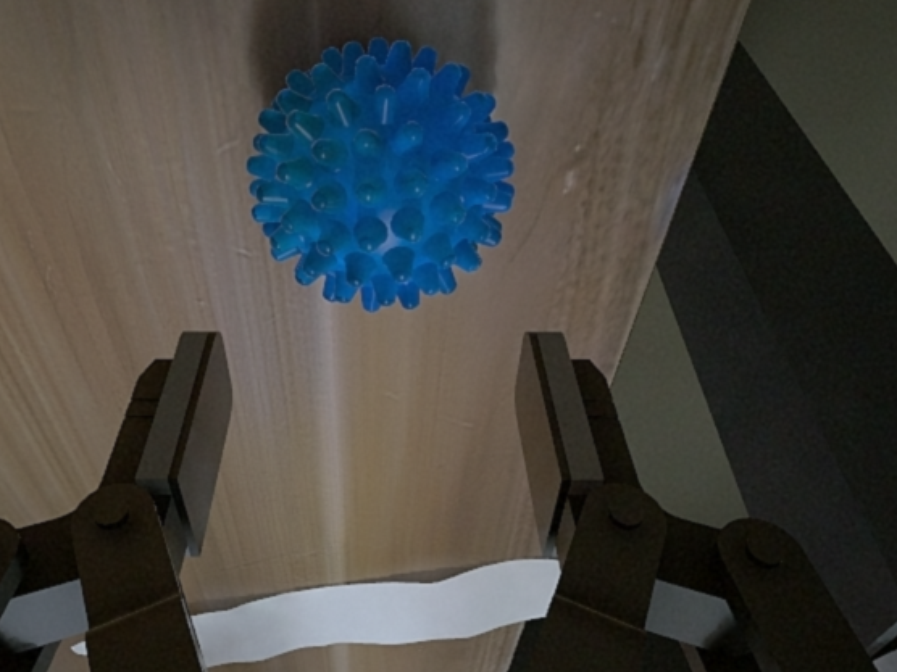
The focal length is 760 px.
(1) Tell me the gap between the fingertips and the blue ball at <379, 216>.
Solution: It's 0.038 meters.
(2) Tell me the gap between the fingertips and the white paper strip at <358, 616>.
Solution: It's 0.345 meters.
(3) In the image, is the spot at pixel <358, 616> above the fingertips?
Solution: No.
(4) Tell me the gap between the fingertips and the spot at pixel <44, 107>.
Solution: It's 0.134 meters.
